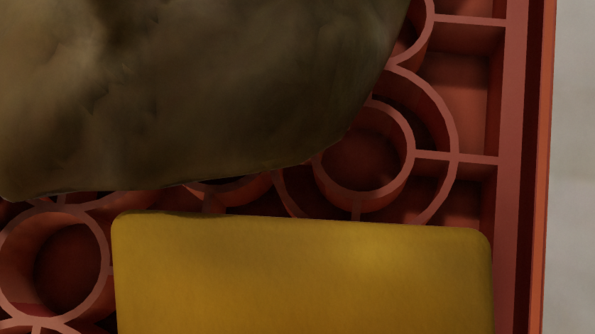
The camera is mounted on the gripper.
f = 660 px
camera to the surface at column 155, row 208 distance pls
The camera is 17.9 centimetres from the surface at column 155, row 208.

What depth does the camera see the surface at column 91, row 204 at?
About 16.1 centimetres.

I'm trying to figure out if the surface at column 0, row 18 or the surface at column 584, row 120 is closer to the camera. Which?
Pretty sure it's the surface at column 0, row 18.

How far is the surface at column 64, row 123 from where the picture was taken?
11.2 centimetres from the camera.

Which is at less depth: the surface at column 347, row 79 or the surface at column 82, row 279?
The surface at column 347, row 79 is closer.

